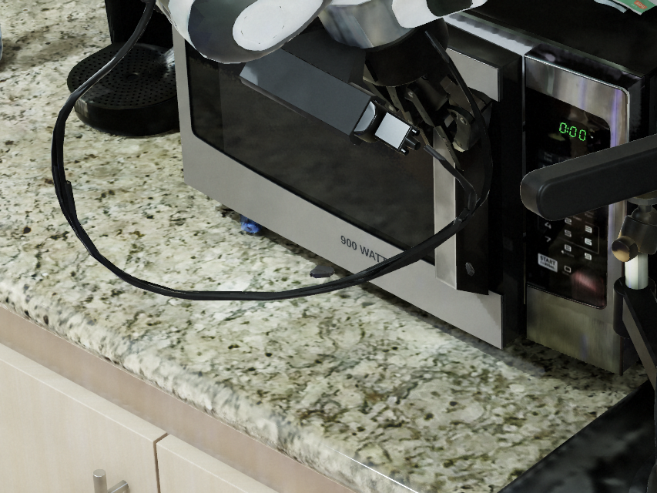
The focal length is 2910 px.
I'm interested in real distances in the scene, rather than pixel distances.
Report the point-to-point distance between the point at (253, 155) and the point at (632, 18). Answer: 0.39 m
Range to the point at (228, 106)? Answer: 2.48 m
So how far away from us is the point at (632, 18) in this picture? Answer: 2.25 m
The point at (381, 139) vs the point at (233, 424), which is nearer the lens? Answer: The point at (381, 139)
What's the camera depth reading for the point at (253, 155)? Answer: 2.48 m
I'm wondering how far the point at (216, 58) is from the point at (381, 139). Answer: 0.13 m
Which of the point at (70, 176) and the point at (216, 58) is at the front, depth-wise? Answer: The point at (216, 58)
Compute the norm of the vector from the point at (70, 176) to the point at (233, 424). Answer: 0.39 m
